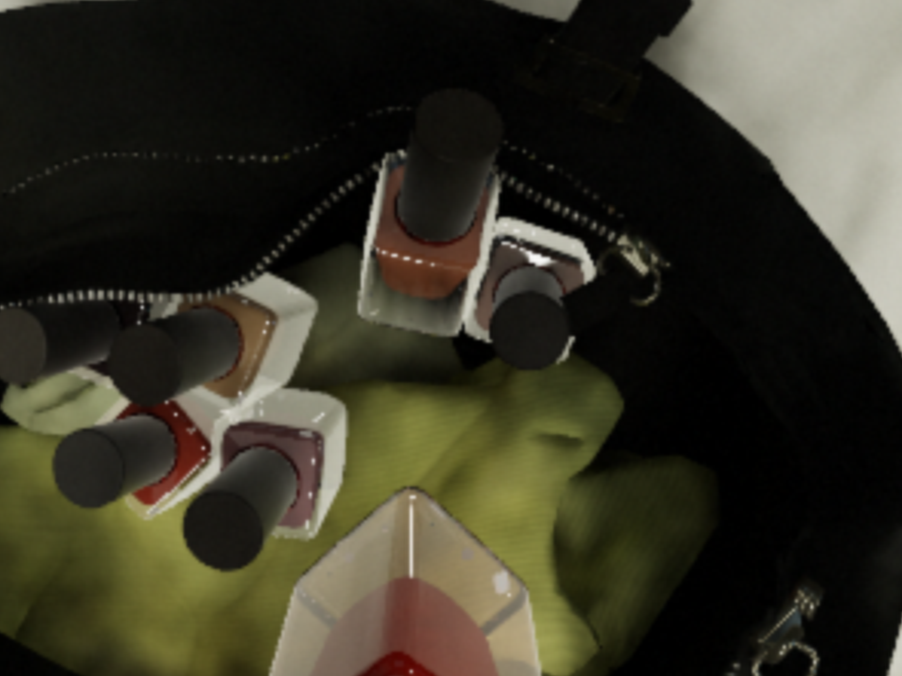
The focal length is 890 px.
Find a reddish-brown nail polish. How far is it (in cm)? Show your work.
Position in the image: (392, 258)
Edges: (367, 234), (488, 258)
Span in pixels = √((488 − 367)² + (258 − 234)²) = 123 px
Real span ≈ 2.7 cm
Distance = focal length × real span / span in pixels = 890 × 2.7 / 123 = 19.5 cm
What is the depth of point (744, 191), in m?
0.174
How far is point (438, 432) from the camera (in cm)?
23.0
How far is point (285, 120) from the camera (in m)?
0.177
